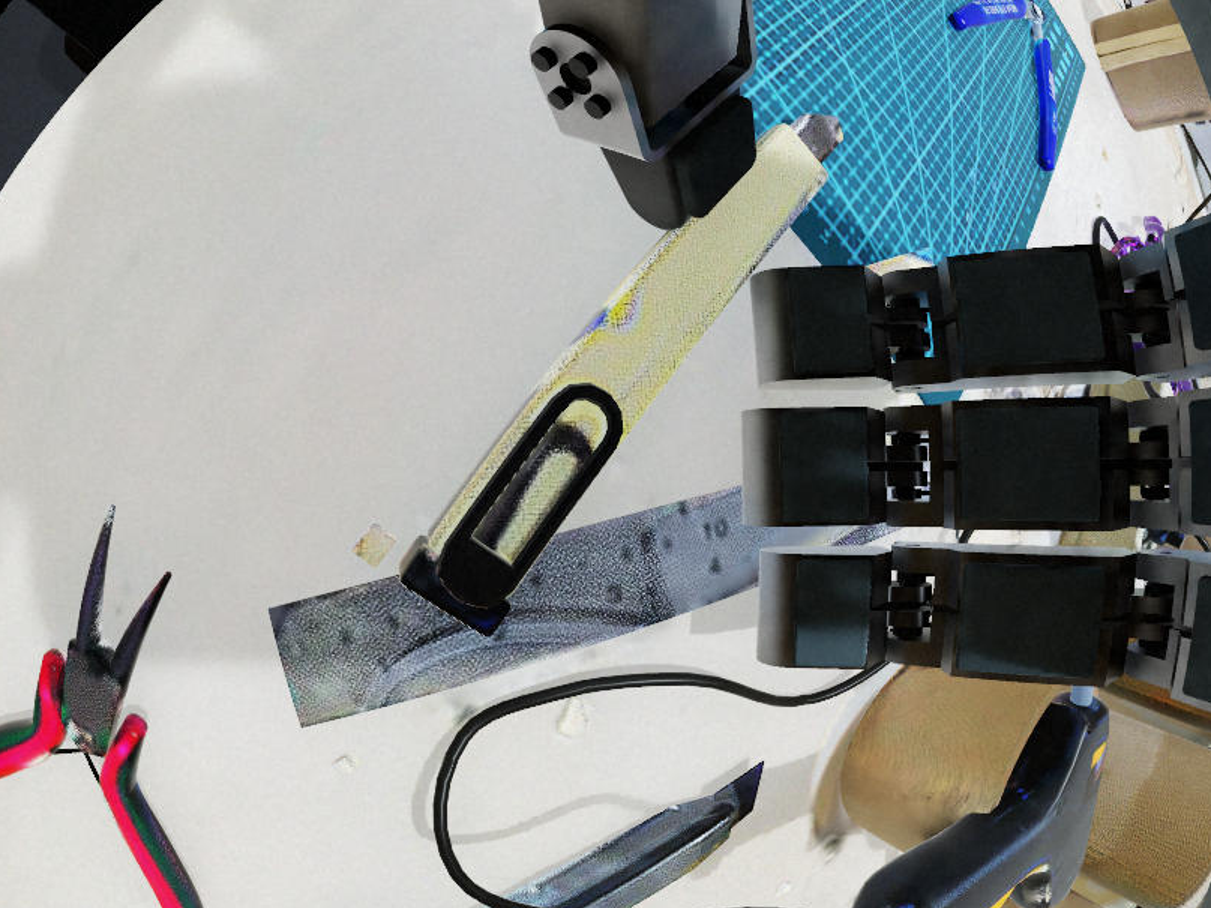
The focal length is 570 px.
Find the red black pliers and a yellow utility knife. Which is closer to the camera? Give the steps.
Red black pliers: pixel (102, 674), depth ≈ 6.6 cm
Yellow utility knife: pixel (706, 264), depth ≈ 10.6 cm
Comparison: 6.6 < 10.6
Closer to the camera: red black pliers
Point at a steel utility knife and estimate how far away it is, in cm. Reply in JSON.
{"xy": [578, 887], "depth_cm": 11.9}
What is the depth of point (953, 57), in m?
0.150
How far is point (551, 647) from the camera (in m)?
0.116
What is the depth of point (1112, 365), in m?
0.084
